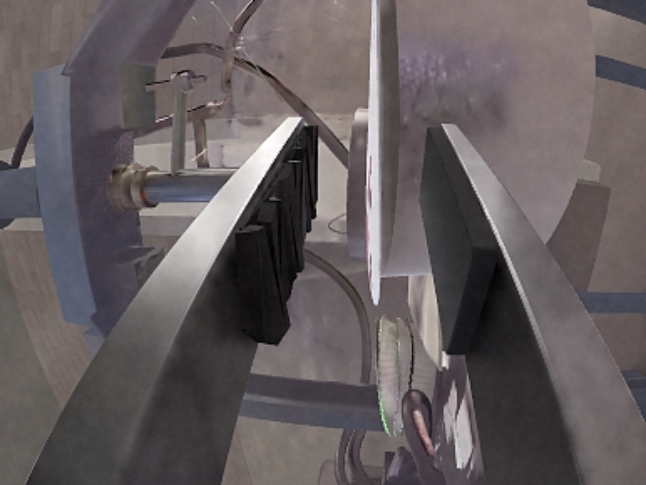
(1) How far does the press ram located at (179, 183) lie from the point of view of this shot?
Solution: About 50.5 cm from the camera.
(2) Is the hose located at (228, 45) less than 140 cm from the camera? Reply YES or NO.
Solution: YES
(3) Report the depth value at the spot at (479, 326).
Solution: Depth: 4.4 cm.
(4) Which has the larger depth value, the spot at (297, 246) or the spot at (427, 405)?
Solution: The spot at (427, 405), by depth.
(5) Of the spot at (46, 467) and the spot at (420, 139), is the latter farther from the camera? Reply YES or NO.
Solution: YES
(6) distance camera the spot at (563, 52)
Solution: It's roughly 10.1 cm from the lens.
